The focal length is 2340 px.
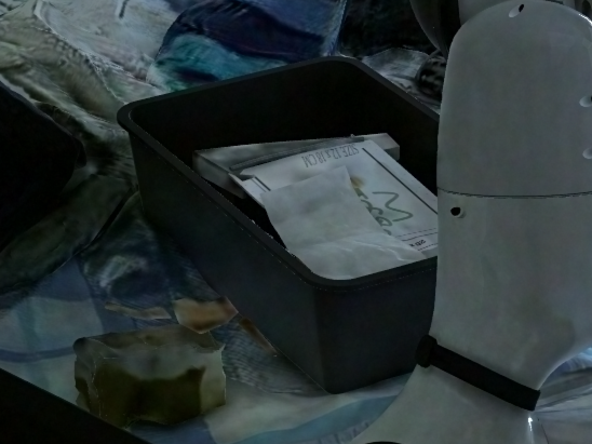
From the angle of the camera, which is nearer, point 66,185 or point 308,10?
point 66,185

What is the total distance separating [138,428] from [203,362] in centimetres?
7.1

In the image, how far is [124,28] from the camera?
2.356m

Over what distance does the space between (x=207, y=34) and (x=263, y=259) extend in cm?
46.0

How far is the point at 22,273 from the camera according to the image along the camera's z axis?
195.5 cm

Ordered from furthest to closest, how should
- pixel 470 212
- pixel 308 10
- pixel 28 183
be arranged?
pixel 308 10 → pixel 28 183 → pixel 470 212

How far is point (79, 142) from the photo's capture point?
2.042 metres

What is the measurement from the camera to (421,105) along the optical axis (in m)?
2.056

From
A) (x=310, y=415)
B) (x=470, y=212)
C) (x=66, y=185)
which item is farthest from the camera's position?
(x=66, y=185)

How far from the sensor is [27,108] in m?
1.971

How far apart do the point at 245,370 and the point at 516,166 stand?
0.600 metres

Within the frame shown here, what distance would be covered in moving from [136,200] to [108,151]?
2.27 inches

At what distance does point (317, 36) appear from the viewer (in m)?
2.327

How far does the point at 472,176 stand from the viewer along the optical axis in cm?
133.9

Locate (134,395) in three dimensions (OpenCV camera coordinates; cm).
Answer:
(-12.3, 13.2, 178.2)

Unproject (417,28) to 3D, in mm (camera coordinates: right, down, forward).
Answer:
(124, -197, 2385)

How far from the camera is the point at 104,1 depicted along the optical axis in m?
2.369

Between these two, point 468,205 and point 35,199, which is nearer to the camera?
point 468,205

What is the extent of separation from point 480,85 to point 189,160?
0.787 meters

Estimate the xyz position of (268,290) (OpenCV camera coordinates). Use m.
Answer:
(-0.022, 0.055, 1.881)

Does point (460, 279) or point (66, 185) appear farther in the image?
point (66, 185)

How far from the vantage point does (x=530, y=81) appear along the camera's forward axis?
1.322 meters
